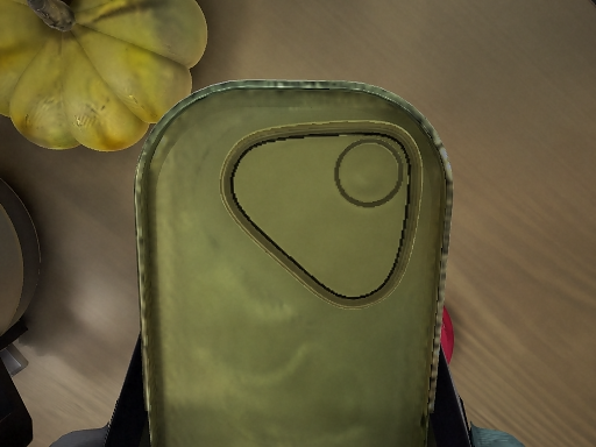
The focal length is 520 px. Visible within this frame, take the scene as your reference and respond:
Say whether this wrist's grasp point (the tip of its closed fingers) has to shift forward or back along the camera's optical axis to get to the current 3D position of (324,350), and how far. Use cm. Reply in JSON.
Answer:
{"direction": "back", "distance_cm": 3.0}

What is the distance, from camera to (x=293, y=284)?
0.099m

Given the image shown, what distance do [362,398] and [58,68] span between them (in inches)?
9.67

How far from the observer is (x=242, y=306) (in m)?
0.100

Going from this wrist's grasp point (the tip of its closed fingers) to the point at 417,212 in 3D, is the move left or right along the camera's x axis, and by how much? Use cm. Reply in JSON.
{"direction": "right", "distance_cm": 2.4}

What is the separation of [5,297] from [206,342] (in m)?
0.253

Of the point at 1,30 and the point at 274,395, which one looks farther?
the point at 1,30

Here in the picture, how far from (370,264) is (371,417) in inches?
1.29

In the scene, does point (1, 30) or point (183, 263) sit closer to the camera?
point (183, 263)

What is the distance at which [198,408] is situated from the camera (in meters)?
0.105

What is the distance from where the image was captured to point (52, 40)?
27.0 cm

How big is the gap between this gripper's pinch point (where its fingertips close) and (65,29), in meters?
0.222

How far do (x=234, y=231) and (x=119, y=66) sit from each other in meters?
0.208

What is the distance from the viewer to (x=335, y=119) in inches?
3.60

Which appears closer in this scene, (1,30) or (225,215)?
(225,215)

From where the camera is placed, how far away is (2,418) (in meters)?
0.296

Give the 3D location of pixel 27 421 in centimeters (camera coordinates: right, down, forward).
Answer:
(-15.5, 11.4, 29.8)

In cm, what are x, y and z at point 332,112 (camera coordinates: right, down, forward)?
(0.6, -2.0, 9.1)

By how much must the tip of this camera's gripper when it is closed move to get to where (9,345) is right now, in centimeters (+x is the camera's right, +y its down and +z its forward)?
(-18.2, 4.9, 20.0)

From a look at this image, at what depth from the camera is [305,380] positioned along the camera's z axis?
103 mm

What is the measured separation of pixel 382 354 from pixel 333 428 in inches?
0.75

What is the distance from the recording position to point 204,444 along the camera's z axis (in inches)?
4.21

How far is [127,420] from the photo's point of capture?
0.329 ft

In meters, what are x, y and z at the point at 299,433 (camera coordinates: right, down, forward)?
(0.000, 0.043, 0.106)
